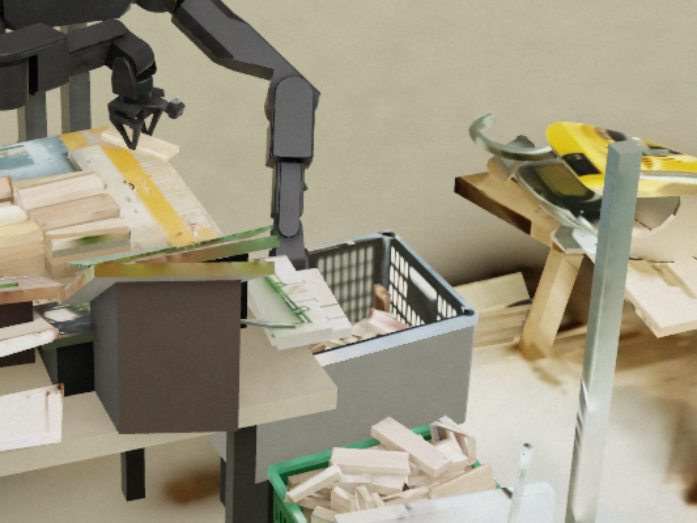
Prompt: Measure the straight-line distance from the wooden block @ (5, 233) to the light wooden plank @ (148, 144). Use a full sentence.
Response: From the wooden block @ (5, 233) to the light wooden plank @ (148, 144) it is 0.46 metres.

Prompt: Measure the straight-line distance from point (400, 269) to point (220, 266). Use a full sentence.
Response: From point (400, 269) to point (220, 266) it is 1.19 metres.

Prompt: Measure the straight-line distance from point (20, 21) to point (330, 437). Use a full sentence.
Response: From point (20, 21) to point (330, 437) it is 1.01 metres.

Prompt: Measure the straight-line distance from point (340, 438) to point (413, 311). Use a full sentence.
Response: From point (340, 438) to point (413, 311) it is 0.34 metres.

